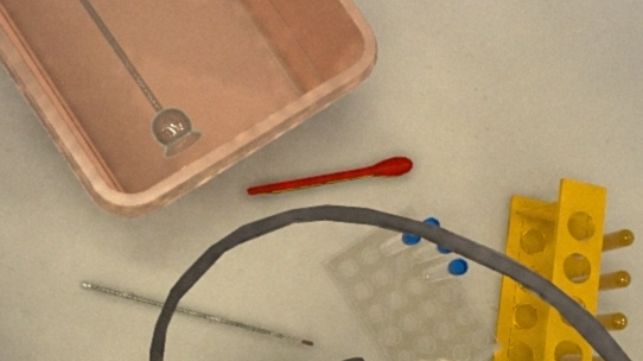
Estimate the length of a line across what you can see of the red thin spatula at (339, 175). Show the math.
Physical span ~ 14.1 cm
Edge pixels: (247, 191), (412, 164)
Span in pixels = sqrt((412 - 247)**2 + (191 - 164)**2) = 167 px
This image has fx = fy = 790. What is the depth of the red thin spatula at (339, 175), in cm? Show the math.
Distance from the camera = focal length * physical span / span in pixels = 790 * 14.1 / 167 = 66.7 cm
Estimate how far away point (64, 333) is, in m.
0.581
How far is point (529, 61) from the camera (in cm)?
72.1
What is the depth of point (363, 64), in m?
0.525
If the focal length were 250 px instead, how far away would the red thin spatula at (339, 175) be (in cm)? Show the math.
Distance from the camera = focal length * physical span / span in pixels = 250 * 14.1 / 167 = 21.1 cm
